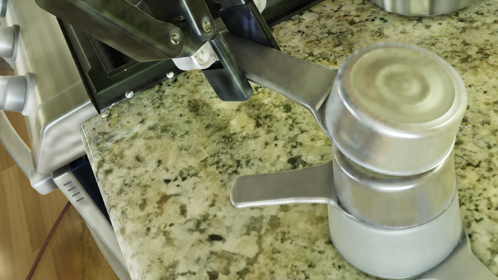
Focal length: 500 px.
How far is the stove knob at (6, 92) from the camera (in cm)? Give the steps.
Real size ≈ 3.9 cm
Edges: (5, 110), (9, 75)
Apparent size = √((9 − 5)² + (110 − 75)²) = 35 px
Depth = focal length × real size ÷ apparent size = 500 × 3.9 ÷ 35 = 55.7 cm
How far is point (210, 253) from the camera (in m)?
0.354
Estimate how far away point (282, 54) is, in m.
0.253
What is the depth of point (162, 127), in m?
0.463
